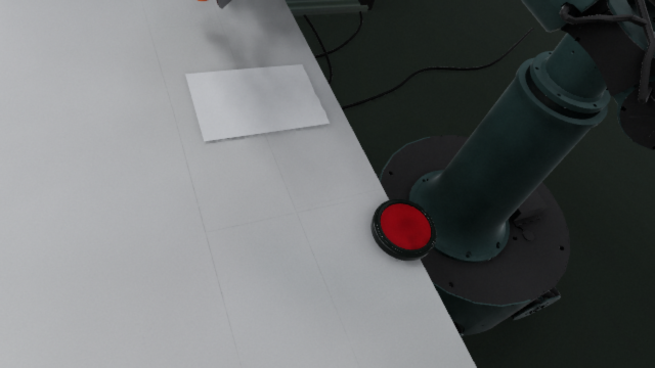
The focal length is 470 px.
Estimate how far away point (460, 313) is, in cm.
102.8
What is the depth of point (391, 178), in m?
1.126
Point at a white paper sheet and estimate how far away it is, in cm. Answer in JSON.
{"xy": [253, 98], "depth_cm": 55.0}
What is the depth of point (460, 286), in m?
0.993
